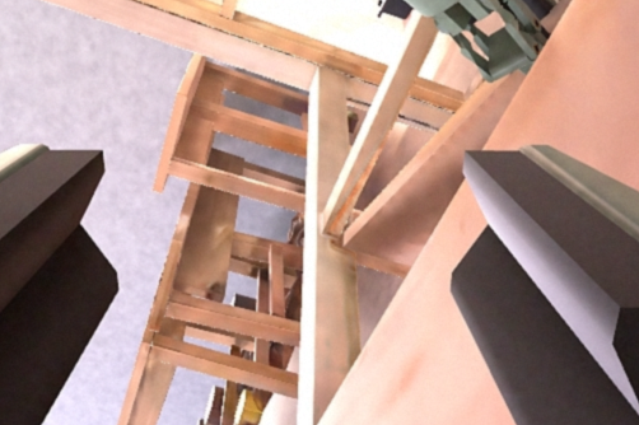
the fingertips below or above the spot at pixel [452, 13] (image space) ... below
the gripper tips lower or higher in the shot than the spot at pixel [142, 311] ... higher
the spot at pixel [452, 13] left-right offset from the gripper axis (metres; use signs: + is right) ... 0.087
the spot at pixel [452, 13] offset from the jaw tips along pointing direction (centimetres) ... 30.5
